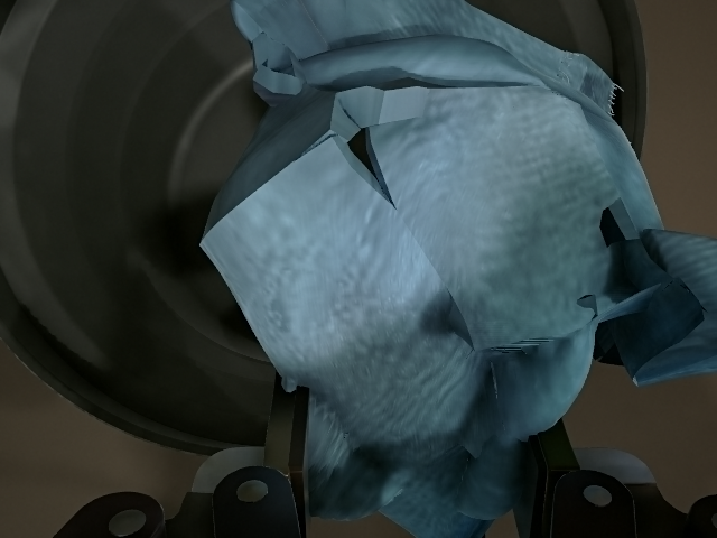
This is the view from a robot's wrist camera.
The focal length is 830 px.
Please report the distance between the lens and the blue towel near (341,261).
The blue towel near (341,261) has a depth from the camera of 0.141 m.
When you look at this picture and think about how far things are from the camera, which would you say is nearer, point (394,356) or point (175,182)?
Of point (394,356) and point (175,182), the camera is closer to point (394,356).
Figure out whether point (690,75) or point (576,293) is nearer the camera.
Of point (576,293) and point (690,75), nearest the camera position is point (576,293).
